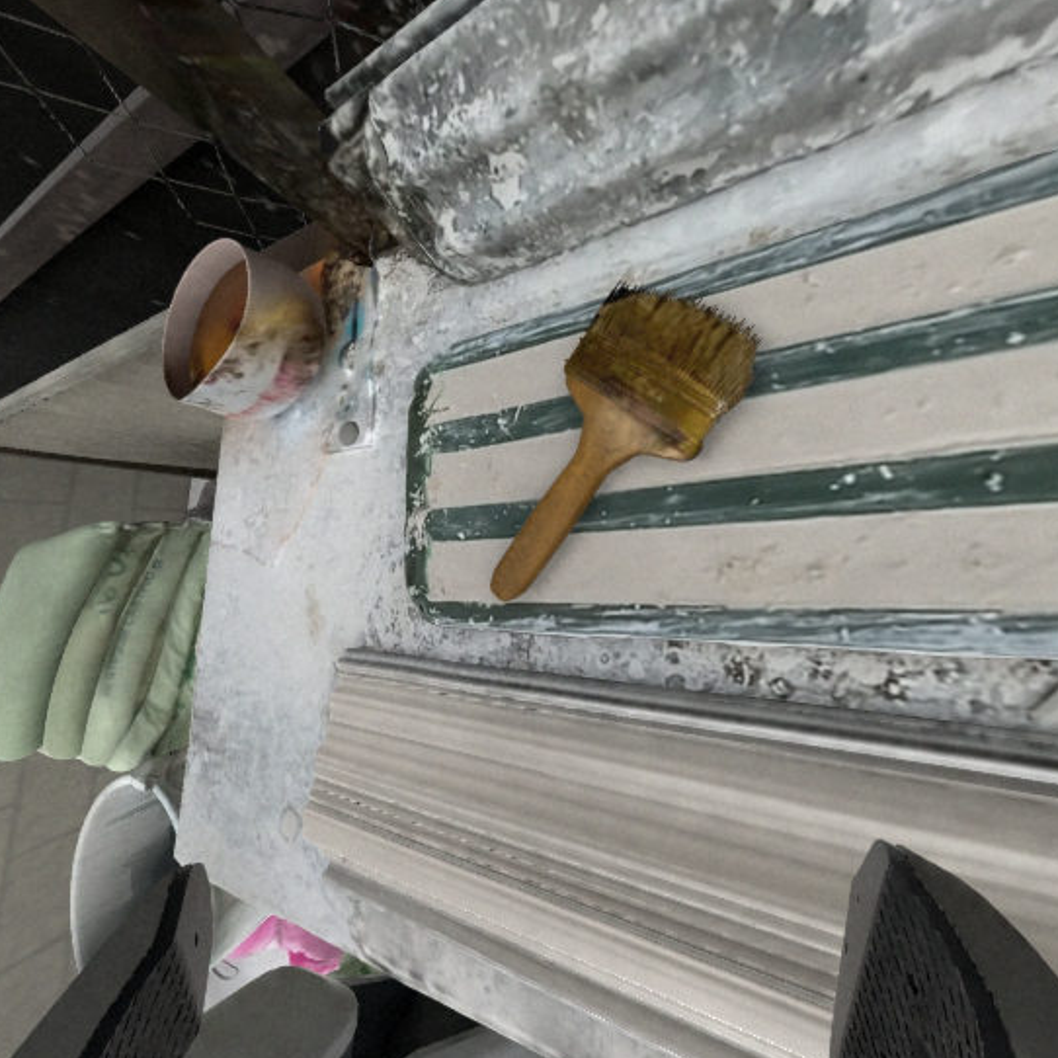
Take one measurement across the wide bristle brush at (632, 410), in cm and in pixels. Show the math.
True span ≈ 21.0 cm
Endpoints: (506, 601), (704, 304)
Span in pixels = sqrt((704 - 506)^2 + (601 - 304)^2) = 357 px
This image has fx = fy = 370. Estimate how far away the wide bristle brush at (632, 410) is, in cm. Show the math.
Distance = focal length * true span / span in pixels = 370 * 21.0 / 357 = 21.8 cm
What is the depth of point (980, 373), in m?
0.17
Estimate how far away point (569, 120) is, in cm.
22.3
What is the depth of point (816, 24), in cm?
18.5
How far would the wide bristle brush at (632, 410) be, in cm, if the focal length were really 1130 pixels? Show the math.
Distance = focal length * true span / span in pixels = 1130 * 21.0 / 357 = 66.5 cm
